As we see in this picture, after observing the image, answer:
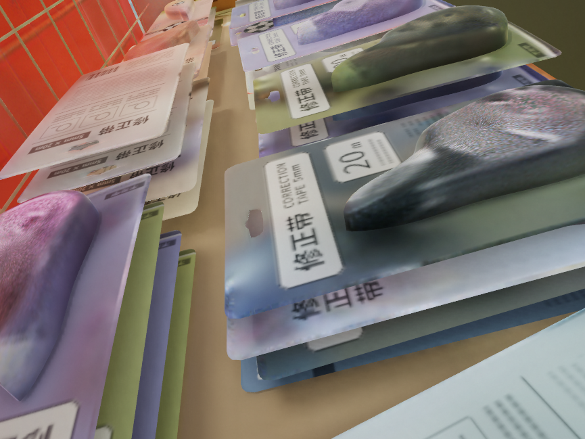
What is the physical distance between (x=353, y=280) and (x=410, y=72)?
14.0 cm

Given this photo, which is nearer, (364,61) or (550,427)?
(550,427)

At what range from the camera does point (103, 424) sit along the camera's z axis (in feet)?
0.423

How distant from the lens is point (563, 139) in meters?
0.133

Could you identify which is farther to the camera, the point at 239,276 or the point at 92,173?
the point at 92,173

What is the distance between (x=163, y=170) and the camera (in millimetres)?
251

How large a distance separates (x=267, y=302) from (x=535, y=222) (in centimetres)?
8.1

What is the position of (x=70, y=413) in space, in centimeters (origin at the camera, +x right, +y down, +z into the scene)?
(-5.6, 4.9, 11.5)

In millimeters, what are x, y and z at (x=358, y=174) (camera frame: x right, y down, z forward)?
(25, -17, 170)

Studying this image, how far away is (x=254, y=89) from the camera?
26.5 centimetres

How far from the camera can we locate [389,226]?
0.143m

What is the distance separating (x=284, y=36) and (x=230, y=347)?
271mm

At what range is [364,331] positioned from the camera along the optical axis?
15.2 cm

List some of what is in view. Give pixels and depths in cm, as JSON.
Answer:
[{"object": "grey-green pack", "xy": [527, 166], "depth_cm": 13.5}, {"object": "square grid panel", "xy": [5, 107], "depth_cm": 27.7}, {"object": "purple correction tape pack", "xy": [376, 14], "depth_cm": 30.9}]

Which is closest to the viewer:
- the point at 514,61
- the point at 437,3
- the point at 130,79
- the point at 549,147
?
the point at 549,147

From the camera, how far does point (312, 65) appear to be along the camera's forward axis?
10.70 inches

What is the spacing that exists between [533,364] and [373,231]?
0.187 ft

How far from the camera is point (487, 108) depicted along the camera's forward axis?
6.12 inches
